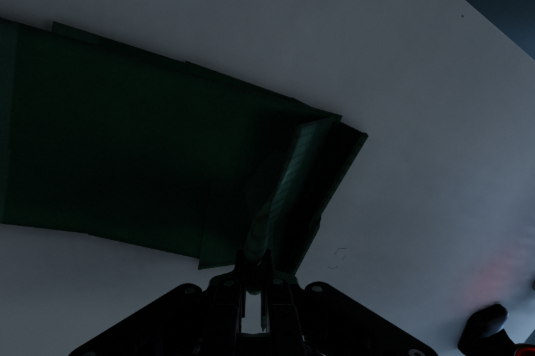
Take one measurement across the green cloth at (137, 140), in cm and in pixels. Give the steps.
Physical size ≈ 13.9 cm
Edge pixels: (102, 237), (169, 57)
Apparent size = √((169 - 102)² + (237 - 57)²) = 192 px
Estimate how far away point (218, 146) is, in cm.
22.4
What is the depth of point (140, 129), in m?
0.201
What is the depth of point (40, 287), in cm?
23.0
